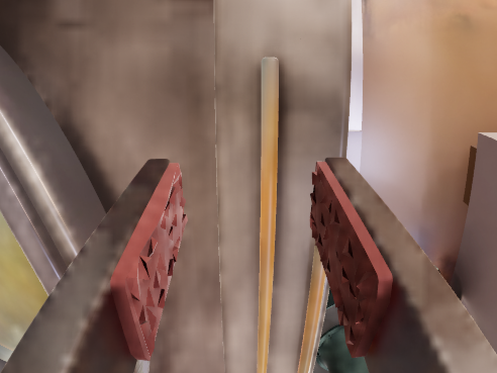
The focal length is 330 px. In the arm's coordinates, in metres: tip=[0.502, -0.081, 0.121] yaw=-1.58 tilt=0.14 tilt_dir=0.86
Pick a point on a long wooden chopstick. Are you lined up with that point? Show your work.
Long wooden chopstick: pixel (307, 340)
Spot straight below the gripper: (263, 128)
Offset right in the picture ≈ 0.030 m
Offset up in the picture ≈ -0.132 m
Picture right, in the arm's axes = (cos(yaw), sin(yaw)) = (cos(-1.58), sin(-1.58)) = (-0.009, -1.000)
Picture up, in the arm's axes = (-sin(yaw), cos(yaw)) = (1.000, -0.009)
Move = offset right × picture right + offset up × picture up = 0.030 × (-0.009, -1.000) + (-0.132) × (1.000, -0.009) = (-0.132, -0.029) m
Goal = tip + move = (0.502, -0.081) + (-0.132, -0.029) = (0.370, -0.110) m
Length of the move = √((-0.132)² + (-0.029)²) = 0.135 m
Lined up (within 0.02 m)? 0.135 ≥ 0.02, so no
